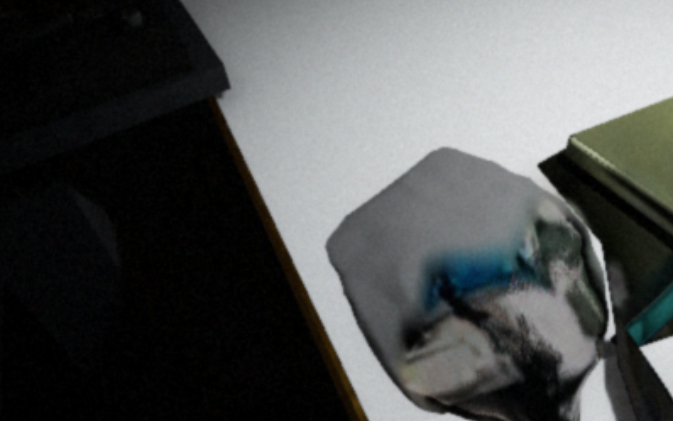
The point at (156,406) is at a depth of 40.3 cm.
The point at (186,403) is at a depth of 41.6 cm.
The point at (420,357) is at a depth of 14.6 cm.
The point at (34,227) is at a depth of 26.9 cm.
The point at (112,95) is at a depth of 22.8 cm.
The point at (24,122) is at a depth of 21.9 cm.
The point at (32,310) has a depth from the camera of 30.0 cm.
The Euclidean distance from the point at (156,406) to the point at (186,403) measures 2.3 cm.
